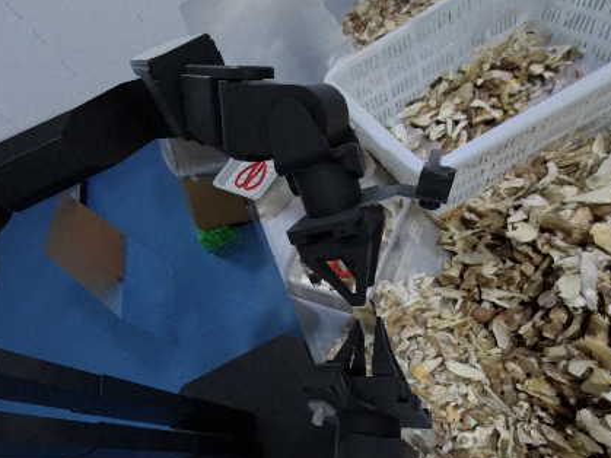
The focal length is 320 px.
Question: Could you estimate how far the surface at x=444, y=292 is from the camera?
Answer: 559 mm

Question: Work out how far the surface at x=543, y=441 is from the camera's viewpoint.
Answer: 373 mm

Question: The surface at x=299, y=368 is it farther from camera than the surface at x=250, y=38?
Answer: no

